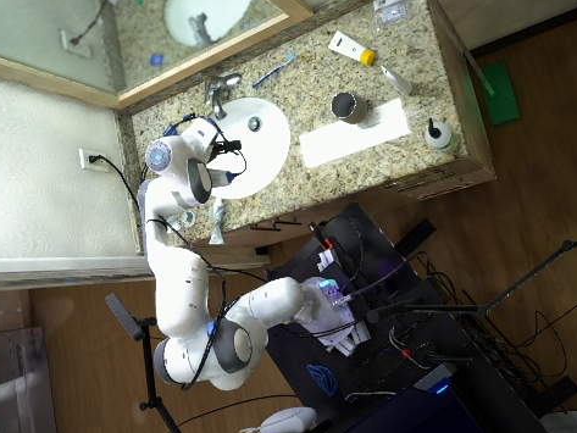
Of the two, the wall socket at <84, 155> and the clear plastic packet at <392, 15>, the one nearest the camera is the clear plastic packet.
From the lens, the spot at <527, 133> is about 223 centimeters away.
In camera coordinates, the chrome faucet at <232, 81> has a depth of 191 centimeters.
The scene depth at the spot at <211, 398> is 292 centimeters.
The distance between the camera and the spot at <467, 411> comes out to 149 centimeters.
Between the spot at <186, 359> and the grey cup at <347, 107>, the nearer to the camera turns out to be the spot at <186, 359>.
